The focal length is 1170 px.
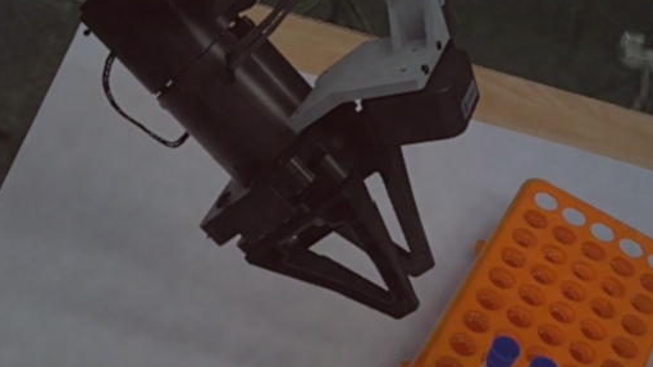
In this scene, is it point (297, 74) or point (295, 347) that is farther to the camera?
point (295, 347)

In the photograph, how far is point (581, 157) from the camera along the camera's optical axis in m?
0.94

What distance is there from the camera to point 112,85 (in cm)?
86.2

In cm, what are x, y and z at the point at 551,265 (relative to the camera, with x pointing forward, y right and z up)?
(77.8, 15.0, -5.5)

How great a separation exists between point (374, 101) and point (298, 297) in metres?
0.30

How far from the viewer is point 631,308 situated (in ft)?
2.52

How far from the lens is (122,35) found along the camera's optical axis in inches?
20.06

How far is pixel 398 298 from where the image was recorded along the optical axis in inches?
21.82

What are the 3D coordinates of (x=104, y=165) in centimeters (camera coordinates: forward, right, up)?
(80.6, -15.4, 1.2)

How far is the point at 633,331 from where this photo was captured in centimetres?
79.6

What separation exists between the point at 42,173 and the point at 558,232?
0.37 metres

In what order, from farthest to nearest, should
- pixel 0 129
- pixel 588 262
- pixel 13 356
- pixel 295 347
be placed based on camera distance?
pixel 0 129 → pixel 588 262 → pixel 295 347 → pixel 13 356

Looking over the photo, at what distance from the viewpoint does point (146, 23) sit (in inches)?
19.87

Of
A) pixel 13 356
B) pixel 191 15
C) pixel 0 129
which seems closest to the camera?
pixel 191 15

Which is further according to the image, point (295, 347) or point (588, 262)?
point (588, 262)

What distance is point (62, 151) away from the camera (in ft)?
2.64

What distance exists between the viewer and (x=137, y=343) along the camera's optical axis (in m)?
0.71

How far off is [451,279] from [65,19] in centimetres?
115.2

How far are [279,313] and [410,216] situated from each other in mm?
210

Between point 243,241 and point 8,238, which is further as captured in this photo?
point 8,238

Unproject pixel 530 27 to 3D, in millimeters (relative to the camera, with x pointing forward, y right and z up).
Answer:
(2100, 367, 281)

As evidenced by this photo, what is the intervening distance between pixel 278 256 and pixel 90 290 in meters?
0.23

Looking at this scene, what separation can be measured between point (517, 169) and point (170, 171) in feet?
0.90
